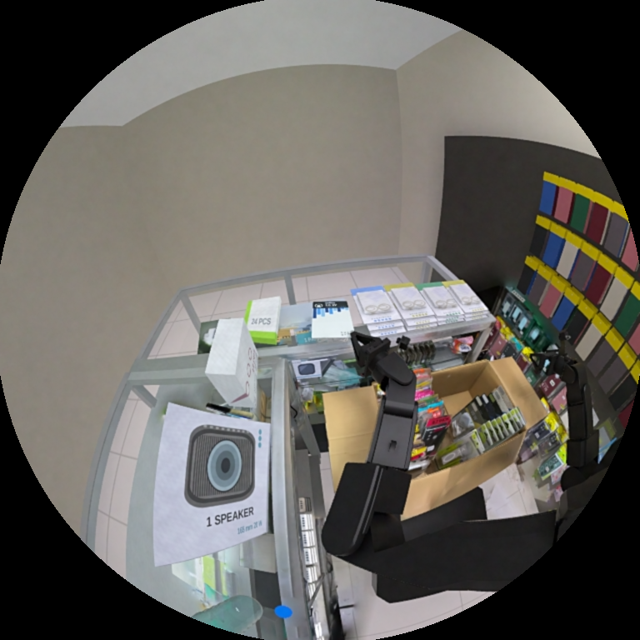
Q1. dist point column 395, row 256 to the white box at pixel column 232, row 367 (mm)?
A1. 931 mm

Q2. Which is the closer of the two, the boxed speaker at pixel column 196, row 483 or the flat white package at pixel column 377, row 307?
A2. the boxed speaker

Q3. I'd like the distance from the camera to point column 441, row 439. In mm, please.
A3. 579 mm

Q4. which is deeper point column 355, row 403 or the white box at pixel column 232, row 367
A4. point column 355, row 403

Q5. For point column 395, row 256 and point column 245, row 460, whose distance to the camera is larger?
A5. point column 395, row 256

Q6. Could you estimate how far point column 422, row 409 is from the camera (mm)?
A6. 594 mm

